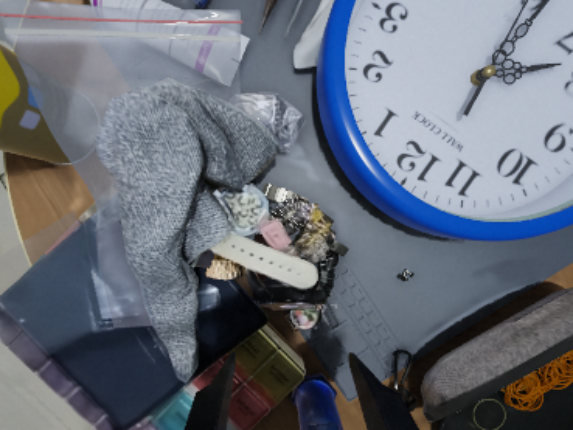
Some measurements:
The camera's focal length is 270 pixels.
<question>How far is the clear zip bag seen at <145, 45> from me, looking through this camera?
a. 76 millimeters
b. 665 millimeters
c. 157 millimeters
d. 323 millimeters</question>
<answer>c.</answer>
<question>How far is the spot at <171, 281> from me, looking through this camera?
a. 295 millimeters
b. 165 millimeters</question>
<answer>b.</answer>
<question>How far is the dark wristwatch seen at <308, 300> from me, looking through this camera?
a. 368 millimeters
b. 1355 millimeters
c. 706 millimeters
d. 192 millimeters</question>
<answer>d.</answer>
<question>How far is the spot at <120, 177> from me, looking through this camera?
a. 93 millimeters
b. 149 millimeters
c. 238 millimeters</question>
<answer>b.</answer>
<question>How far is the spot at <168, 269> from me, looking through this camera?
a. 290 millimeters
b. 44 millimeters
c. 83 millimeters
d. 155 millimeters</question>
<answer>d.</answer>
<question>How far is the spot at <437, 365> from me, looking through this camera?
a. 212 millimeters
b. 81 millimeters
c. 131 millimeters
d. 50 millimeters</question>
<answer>a.</answer>
